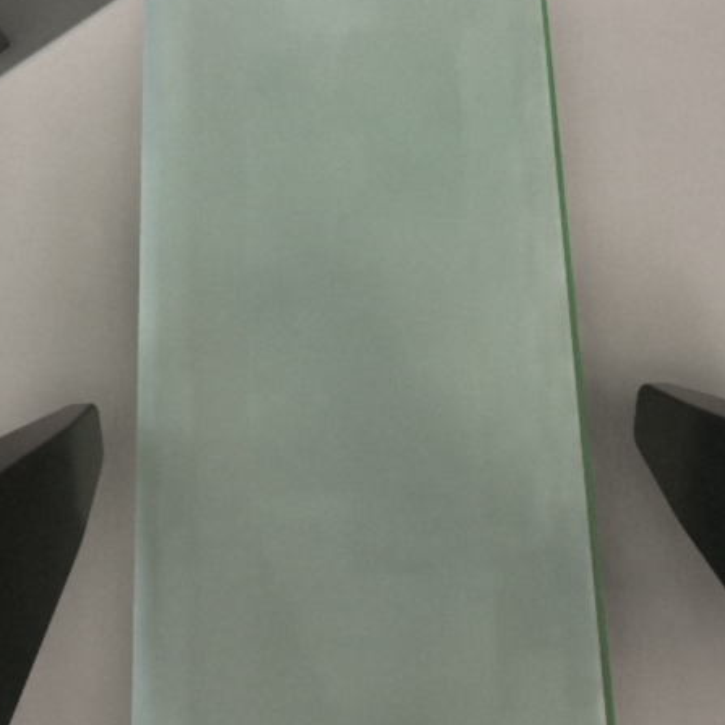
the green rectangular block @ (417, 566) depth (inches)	3.7
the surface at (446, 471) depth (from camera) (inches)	3.7
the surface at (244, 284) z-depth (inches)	3.6
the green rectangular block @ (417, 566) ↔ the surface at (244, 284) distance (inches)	1.7
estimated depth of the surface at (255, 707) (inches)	3.6
